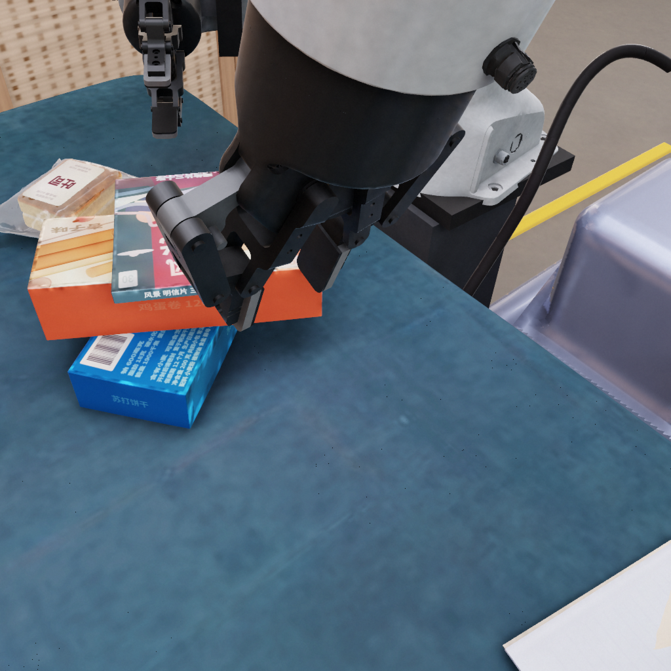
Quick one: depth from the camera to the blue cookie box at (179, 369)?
56.2 centimeters.

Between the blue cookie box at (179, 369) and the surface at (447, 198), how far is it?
37.2 centimeters.

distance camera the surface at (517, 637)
46.5 centimeters.

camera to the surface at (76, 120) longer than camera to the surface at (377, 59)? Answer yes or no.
Yes.

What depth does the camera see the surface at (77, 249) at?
57.2 centimeters.

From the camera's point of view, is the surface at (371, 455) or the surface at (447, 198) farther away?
The surface at (447, 198).

